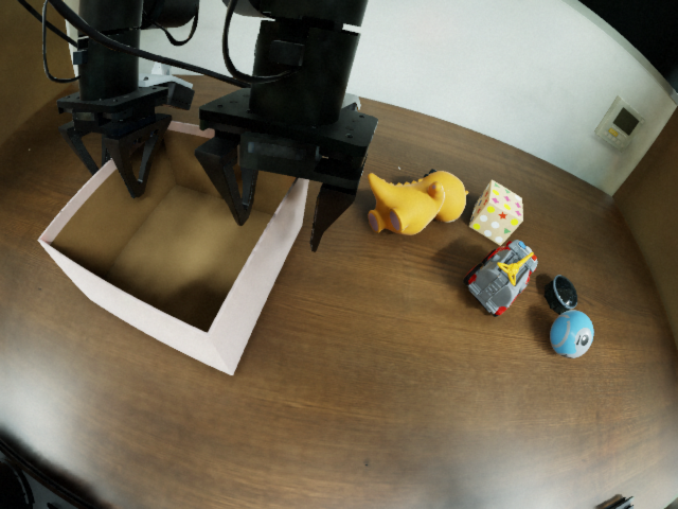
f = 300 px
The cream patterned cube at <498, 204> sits 35.5 cm from the camera.
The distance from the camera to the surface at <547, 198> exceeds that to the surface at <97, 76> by 35.5 cm.
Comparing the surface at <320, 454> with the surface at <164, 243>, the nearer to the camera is the surface at <320, 454>.
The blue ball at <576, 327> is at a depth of 26.7 cm.
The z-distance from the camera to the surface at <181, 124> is 26.8 cm.
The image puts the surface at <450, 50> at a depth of 46.6 cm.
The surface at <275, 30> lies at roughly 11.6 cm from the camera.
